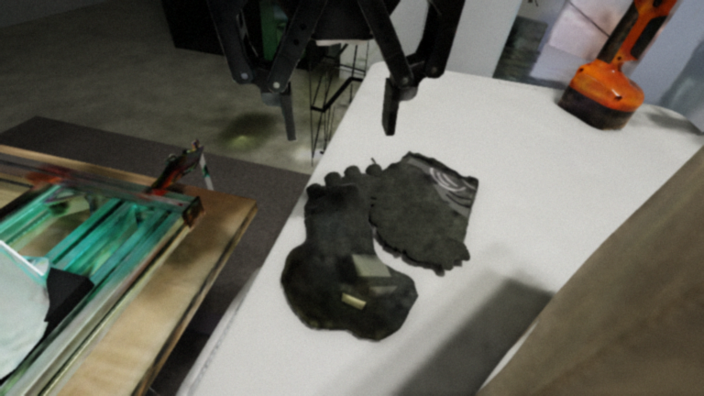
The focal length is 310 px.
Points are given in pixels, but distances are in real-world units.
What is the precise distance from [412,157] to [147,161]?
174.6 centimetres

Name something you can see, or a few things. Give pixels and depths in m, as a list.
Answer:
- black glove [341, 254]: 0.279 m
- orange cordless drill [585, 94]: 0.523 m

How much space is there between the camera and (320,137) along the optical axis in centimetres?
198.1

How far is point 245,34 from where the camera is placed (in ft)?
0.623

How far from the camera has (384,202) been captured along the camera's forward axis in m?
0.339

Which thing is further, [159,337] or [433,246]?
[159,337]

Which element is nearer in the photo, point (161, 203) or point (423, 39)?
point (423, 39)

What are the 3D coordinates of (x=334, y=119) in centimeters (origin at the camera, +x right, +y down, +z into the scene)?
(-12.5, -54.9, 215.9)

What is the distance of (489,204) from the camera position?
363mm

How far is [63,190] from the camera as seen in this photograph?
0.469 meters

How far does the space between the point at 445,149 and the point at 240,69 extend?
1.066ft

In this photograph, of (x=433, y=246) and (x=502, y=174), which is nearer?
(x=433, y=246)

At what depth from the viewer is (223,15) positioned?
16.3cm

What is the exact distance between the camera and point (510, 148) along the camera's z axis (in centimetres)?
45.4

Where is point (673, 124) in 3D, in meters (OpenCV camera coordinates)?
(0.576, -0.132, 0.553)

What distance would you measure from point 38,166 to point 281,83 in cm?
55.4

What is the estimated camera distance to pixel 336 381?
218 millimetres

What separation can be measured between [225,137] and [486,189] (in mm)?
1834
